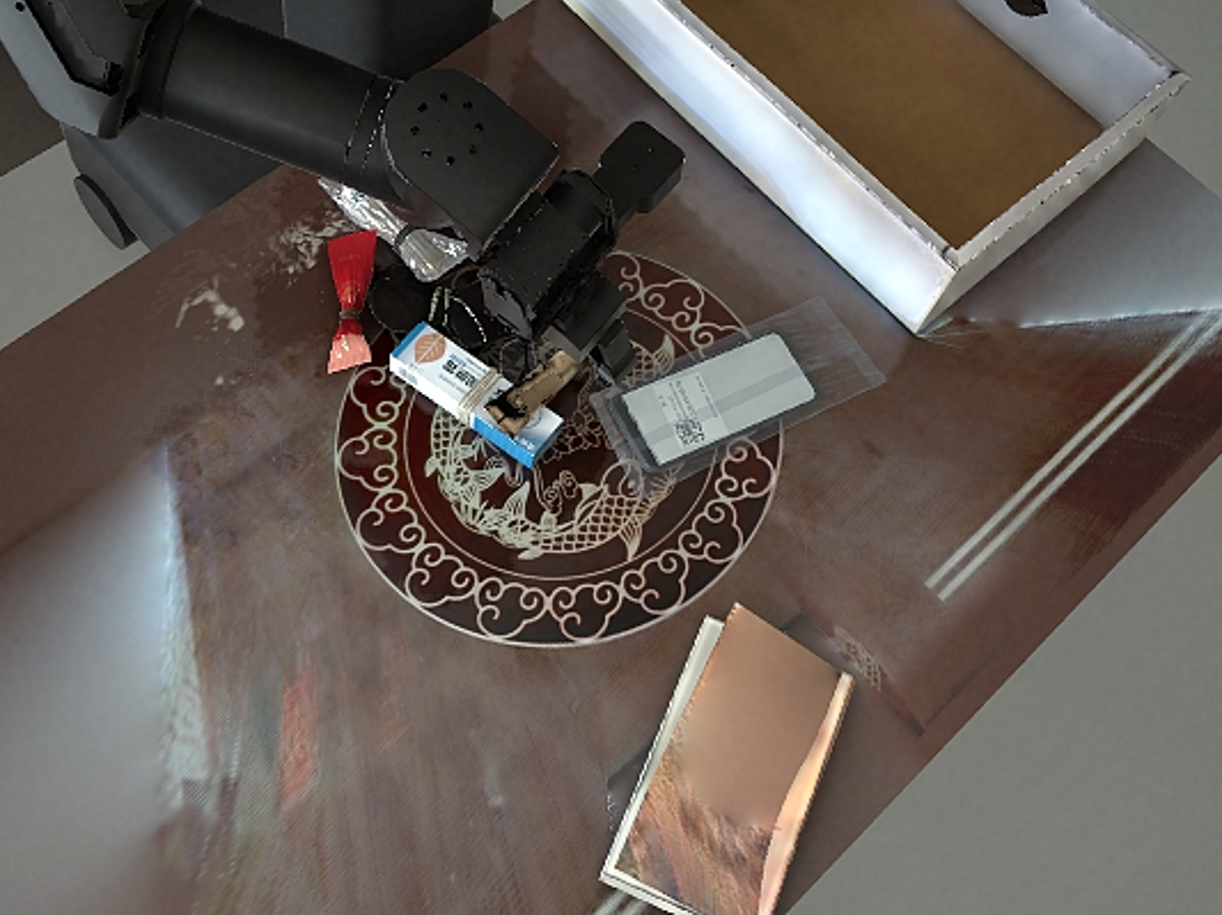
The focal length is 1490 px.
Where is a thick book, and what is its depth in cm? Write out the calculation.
Position in the image: (787, 718)
Edges: (655, 738), (811, 801)
Size in the image = sqrt((811 - 655)**2 + (801 - 738)**2) = 168 px
Real size ~ 12.3 cm
Depth = focal length * real size / size in the image = 1490 * 12.3 / 168 = 109.1 cm
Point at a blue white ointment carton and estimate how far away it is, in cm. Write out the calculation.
Position in the image: (478, 381)
Edges: (456, 419), (493, 369)
Size in the image = sqrt((493 - 456)**2 + (419 - 369)**2) = 62 px
Real size ~ 5.1 cm
Depth = focal length * real size / size in the image = 1490 * 5.1 / 62 = 122.6 cm
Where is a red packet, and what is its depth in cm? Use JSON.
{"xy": [347, 352], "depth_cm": 122.6}
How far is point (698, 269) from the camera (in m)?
1.316
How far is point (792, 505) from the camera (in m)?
1.228
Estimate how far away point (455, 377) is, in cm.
121.4
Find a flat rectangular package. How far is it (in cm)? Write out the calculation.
Position in the image: (707, 420)
Edges: (715, 341), (761, 440)
Size in the image = sqrt((761 - 715)**2 + (440 - 341)**2) = 109 px
Real size ~ 9.8 cm
Depth = focal length * real size / size in the image = 1490 * 9.8 / 109 = 134.0 cm
